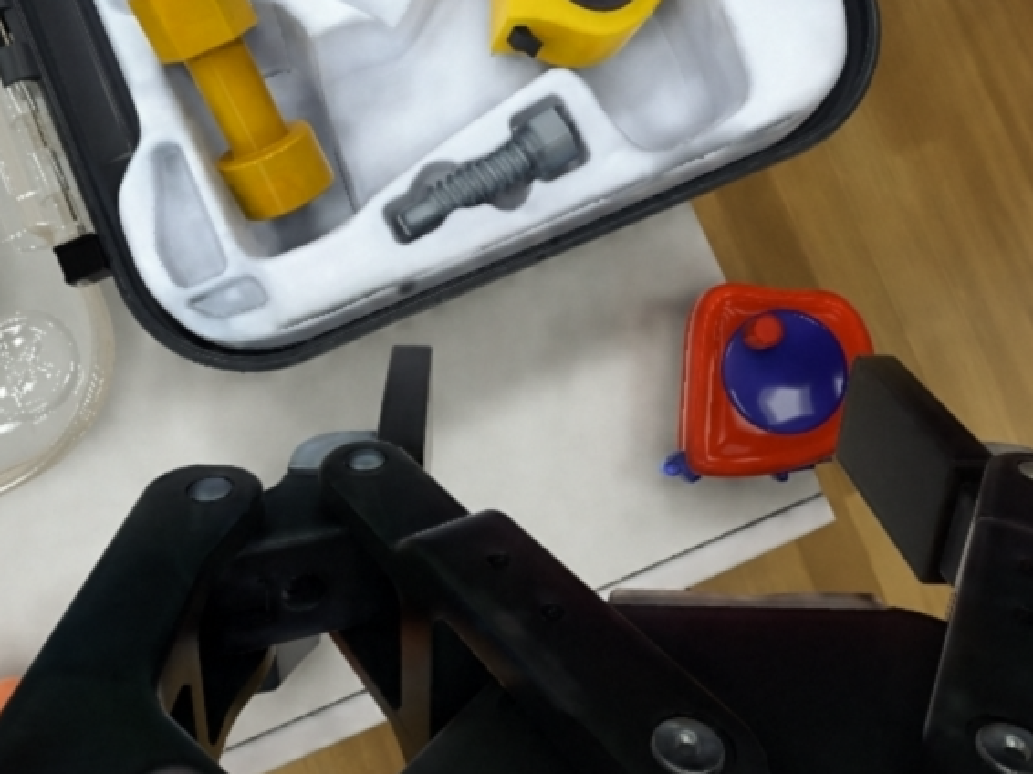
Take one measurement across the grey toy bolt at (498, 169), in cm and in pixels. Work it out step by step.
True span ≈ 5.2 cm
Edge pixels: (403, 227), (569, 128)
Span in pixels = √((569 - 403)² + (227 - 128)²) = 193 px
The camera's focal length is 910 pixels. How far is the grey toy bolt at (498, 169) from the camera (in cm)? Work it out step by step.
Distance = focal length × true span / span in pixels = 910 × 5.2 / 193 = 24.5 cm
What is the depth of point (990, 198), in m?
0.41
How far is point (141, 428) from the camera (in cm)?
28.4
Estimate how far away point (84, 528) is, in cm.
28.0
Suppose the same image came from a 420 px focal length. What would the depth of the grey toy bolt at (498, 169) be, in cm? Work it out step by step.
Distance = focal length × true span / span in pixels = 420 × 5.2 / 193 = 11.3 cm
